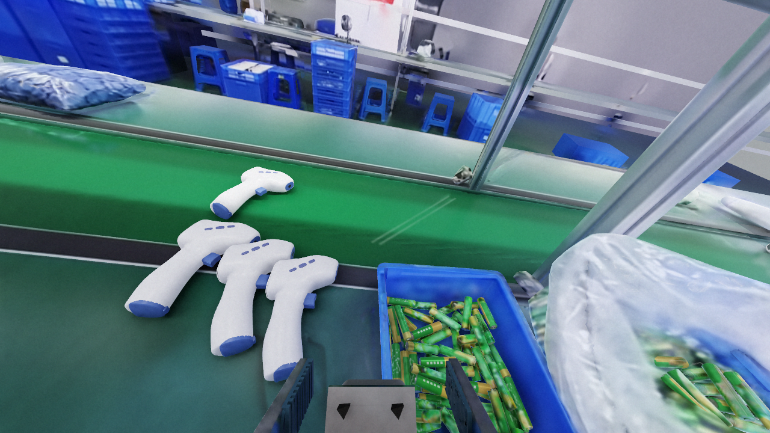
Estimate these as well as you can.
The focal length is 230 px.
need to line the fingers up with the green battery at column 734, row 399, which way, left or right? Return JSON. Answer: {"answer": "right"}
need to line the fingers up with the blue battery bin at column 392, row 279, which way, left or right? Return JSON. Answer: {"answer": "right"}
need to line the fingers up with the white thermometer at column 200, row 242, which way, left or right? Return JSON. Answer: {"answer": "left"}
need to line the fingers up with the spot at column 373, row 214, which way, left or right? Return JSON. Answer: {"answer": "left"}
